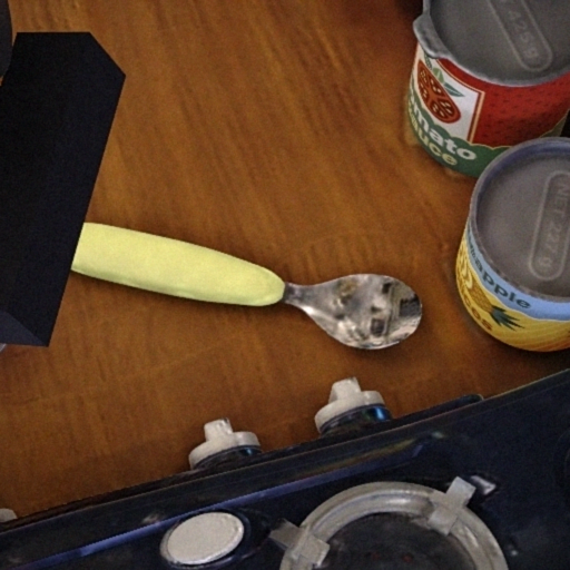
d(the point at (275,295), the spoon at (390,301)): 4.5 centimetres
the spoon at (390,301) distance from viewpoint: 74.6 centimetres
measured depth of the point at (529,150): 71.9 centimetres
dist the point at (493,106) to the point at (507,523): 15.7 centimetres
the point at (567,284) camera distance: 70.3 centimetres
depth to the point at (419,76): 74.1 centimetres
